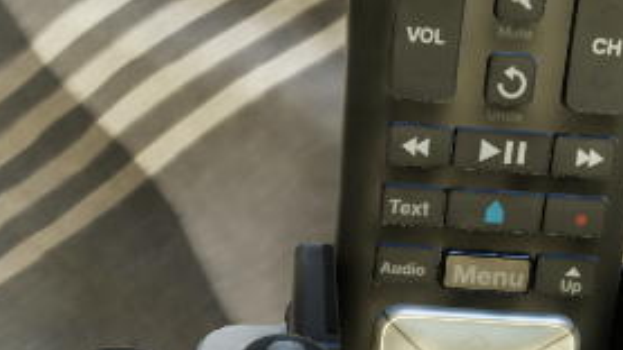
The surface at 252,153 sits 22.4 centimeters from the camera.
For the surface at 328,326 versus the surface at 57,236, closer to the camera is the surface at 328,326.
Of the surface at 393,72 and the surface at 128,131, the one with the larger depth is the surface at 128,131.
Seen from the camera, the surface at 265,306 lies at a depth of 22.3 centimeters.
The surface at 243,117 is at a depth of 22.2 centimeters.
Going straight from the surface at 265,306 to the surface at 393,72 covers 9.1 centimeters.
